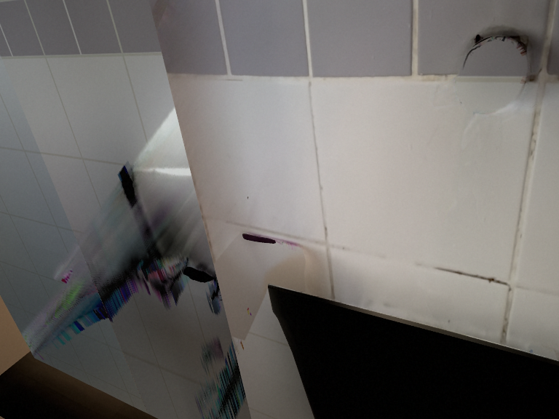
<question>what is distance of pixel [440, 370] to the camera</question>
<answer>The picture puts pixel [440, 370] at a depth of 23.1 inches.</answer>
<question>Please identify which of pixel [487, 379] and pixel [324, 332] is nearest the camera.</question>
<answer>Of pixel [487, 379] and pixel [324, 332], nearest the camera position is pixel [487, 379].</answer>
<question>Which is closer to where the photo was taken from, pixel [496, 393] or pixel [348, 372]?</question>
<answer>Between pixel [496, 393] and pixel [348, 372], the one more in the foreground is pixel [496, 393].</answer>
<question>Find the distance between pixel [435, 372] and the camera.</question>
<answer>Measured from the camera, pixel [435, 372] is 23.4 inches away.</answer>
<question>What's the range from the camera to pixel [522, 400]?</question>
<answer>The scene depth at pixel [522, 400] is 21.5 inches.</answer>
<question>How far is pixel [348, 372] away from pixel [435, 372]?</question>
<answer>Measured in 3D, the distance from pixel [348, 372] to pixel [435, 372] is 5.3 inches.</answer>
